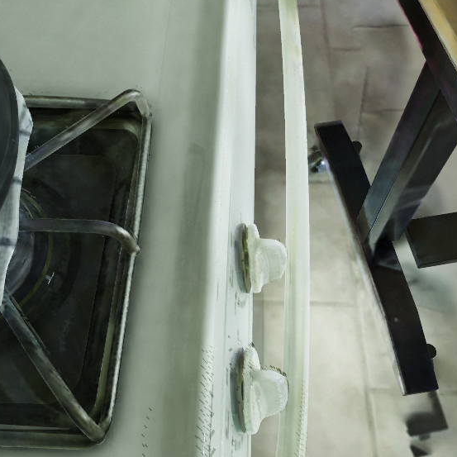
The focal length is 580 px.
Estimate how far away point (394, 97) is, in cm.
157.9
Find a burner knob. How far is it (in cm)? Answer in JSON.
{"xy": [250, 409], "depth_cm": 34.9}
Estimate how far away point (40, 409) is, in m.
0.328
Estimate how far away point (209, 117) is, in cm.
40.5
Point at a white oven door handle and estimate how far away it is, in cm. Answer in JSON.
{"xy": [296, 378], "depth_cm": 43.6}
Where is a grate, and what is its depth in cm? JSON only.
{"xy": [40, 359], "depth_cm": 28.9}
